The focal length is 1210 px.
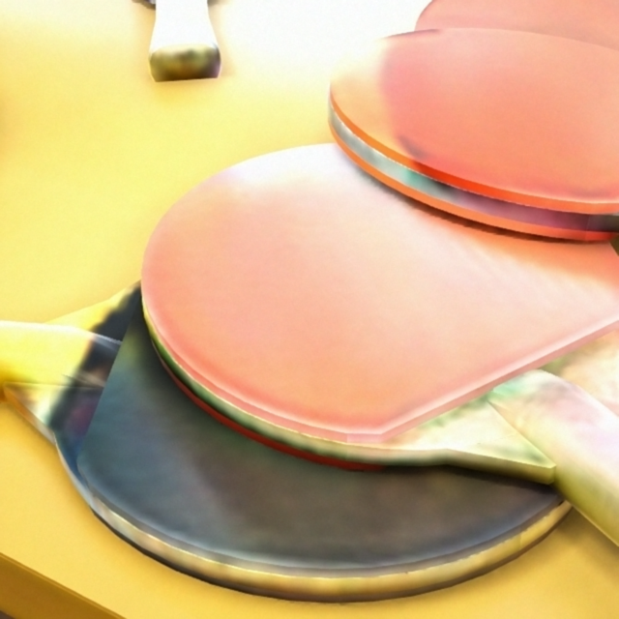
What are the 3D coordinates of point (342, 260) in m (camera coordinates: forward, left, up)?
(0.372, -0.010, 0.015)

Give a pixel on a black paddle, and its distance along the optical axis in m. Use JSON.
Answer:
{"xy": [328, 545], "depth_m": 0.299}

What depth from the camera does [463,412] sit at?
12.64 inches

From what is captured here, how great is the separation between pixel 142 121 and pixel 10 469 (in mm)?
200

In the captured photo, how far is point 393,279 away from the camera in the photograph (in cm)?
36.4

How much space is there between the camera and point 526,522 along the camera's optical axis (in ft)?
0.999

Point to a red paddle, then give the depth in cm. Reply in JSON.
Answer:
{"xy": [556, 149], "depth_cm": 39.8}

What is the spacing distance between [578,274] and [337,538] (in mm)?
118

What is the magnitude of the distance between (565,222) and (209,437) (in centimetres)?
12.9

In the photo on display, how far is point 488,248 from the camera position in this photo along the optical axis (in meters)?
0.375

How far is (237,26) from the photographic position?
569 mm

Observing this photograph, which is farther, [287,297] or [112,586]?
[287,297]

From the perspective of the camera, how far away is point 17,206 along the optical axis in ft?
1.478

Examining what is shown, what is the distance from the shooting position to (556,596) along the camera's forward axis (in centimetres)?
30.2

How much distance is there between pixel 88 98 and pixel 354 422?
0.258 m

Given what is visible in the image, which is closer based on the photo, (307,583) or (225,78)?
(307,583)

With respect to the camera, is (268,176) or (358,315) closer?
(358,315)

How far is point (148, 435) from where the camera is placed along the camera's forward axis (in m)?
0.332

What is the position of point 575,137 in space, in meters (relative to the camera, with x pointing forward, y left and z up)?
(0.407, -0.090, 0.058)
